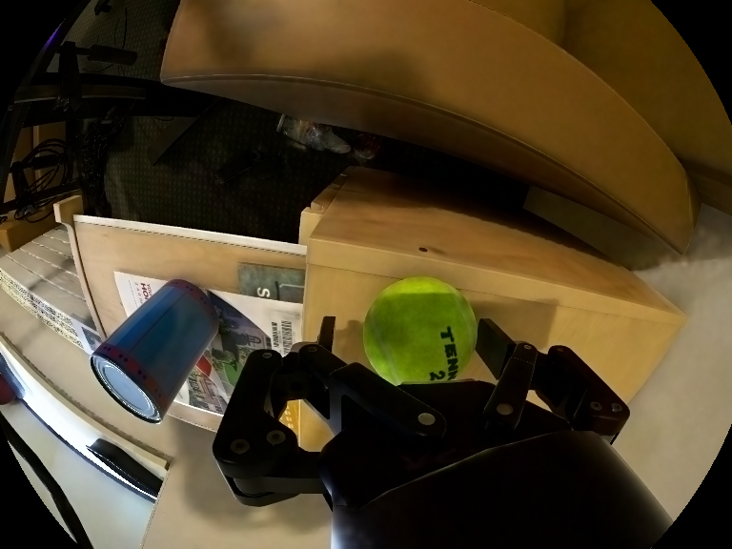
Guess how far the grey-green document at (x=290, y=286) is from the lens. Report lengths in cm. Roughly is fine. Depth: 22 cm.
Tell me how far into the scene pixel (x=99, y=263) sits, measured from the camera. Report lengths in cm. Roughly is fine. Its depth is about 21 cm.
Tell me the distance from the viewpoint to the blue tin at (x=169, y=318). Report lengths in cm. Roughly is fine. It's about 17 cm away.
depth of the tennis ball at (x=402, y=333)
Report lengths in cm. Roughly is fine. Its depth is about 13 cm.
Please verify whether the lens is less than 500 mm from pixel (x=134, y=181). no
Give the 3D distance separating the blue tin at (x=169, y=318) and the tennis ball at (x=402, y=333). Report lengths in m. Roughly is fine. 0.18 m
